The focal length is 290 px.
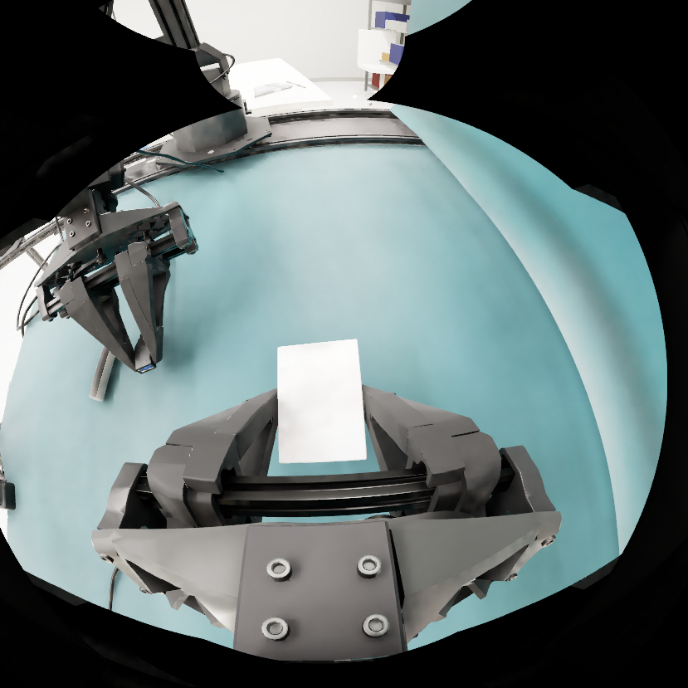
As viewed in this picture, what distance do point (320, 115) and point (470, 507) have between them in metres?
0.709

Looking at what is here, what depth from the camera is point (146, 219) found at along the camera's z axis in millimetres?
170

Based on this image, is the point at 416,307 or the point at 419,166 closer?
the point at 416,307

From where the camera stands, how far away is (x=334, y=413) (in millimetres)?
148

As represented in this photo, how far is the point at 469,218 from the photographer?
1.184 feet

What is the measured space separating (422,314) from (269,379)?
154 mm

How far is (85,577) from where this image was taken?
0.128 metres

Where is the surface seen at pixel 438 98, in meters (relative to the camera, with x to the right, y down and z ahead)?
(0.006, -0.014, 0.012)

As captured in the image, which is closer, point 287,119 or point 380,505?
point 380,505

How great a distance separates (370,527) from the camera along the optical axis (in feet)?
0.162

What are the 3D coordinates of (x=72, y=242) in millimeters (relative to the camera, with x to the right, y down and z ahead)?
(-191, -82, 139)

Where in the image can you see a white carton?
(308, 414)

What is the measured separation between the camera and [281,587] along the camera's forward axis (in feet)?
0.122

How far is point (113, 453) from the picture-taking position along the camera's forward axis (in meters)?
0.192

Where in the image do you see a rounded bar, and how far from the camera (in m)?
(98, 385), 0.205 m

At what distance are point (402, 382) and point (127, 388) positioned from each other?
25.4cm

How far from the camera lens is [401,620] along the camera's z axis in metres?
0.032

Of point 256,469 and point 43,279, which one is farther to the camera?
point 43,279

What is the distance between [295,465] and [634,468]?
1.166ft
